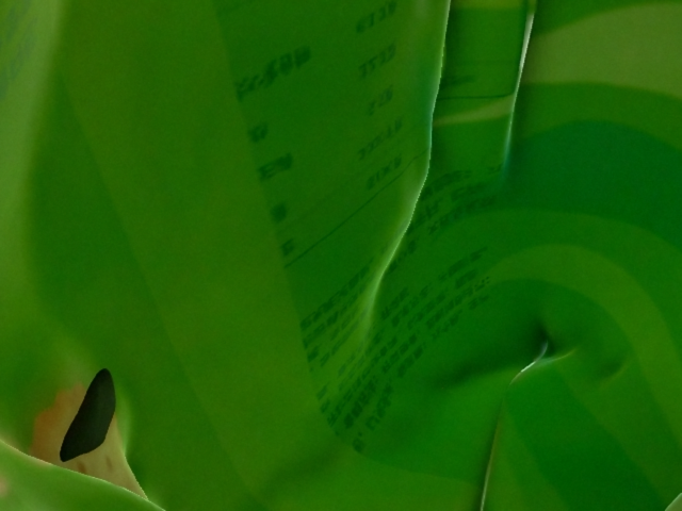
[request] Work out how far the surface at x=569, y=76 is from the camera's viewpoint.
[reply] Around 129 millimetres.
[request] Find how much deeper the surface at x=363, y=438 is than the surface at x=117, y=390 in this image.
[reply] Around 50 millimetres deeper.
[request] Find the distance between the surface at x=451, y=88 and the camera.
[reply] Somewhere near 123 millimetres.
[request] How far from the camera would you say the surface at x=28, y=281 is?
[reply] 68 millimetres, roughly.
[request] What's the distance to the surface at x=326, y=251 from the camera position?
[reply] The depth is 108 millimetres.
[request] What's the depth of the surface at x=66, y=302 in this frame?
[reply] About 75 millimetres from the camera.
